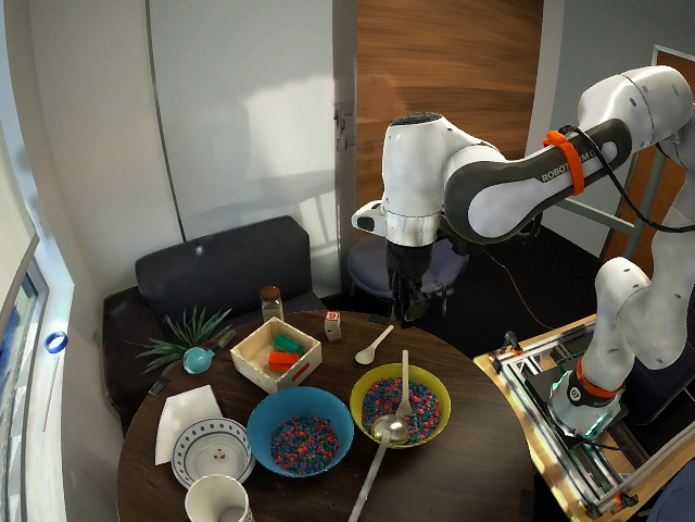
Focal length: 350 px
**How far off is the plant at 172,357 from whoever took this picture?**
1.270 metres.

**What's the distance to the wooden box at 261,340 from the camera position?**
0.741 metres.

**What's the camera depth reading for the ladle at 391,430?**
0.513 metres.

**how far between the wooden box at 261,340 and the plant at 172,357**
0.770 metres.

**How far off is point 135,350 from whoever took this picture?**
1.300 metres.

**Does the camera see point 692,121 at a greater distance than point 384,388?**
No.

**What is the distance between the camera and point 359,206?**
2.289 metres.

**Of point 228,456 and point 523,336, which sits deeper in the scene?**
Point 523,336.

